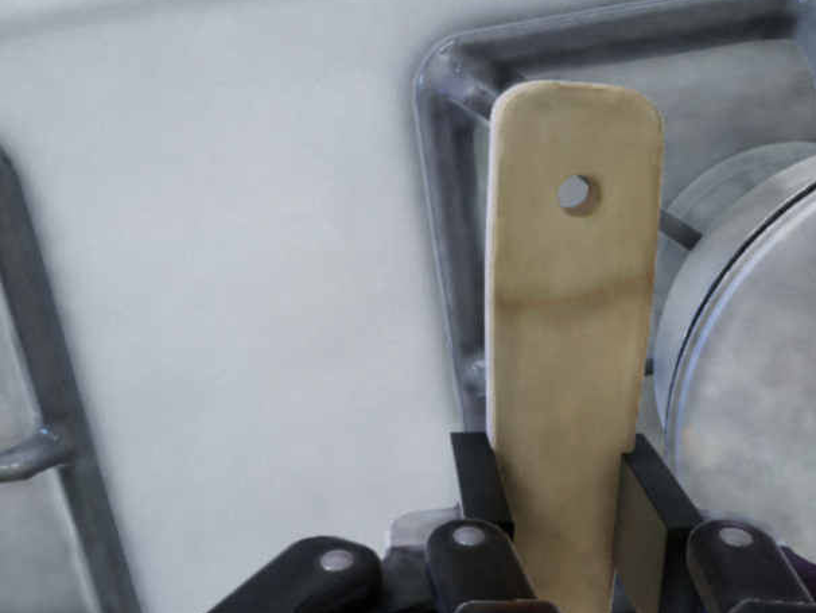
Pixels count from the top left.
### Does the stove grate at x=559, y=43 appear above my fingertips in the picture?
yes

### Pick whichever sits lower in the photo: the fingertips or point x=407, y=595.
point x=407, y=595

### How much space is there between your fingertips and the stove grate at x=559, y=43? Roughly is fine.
about 18 cm

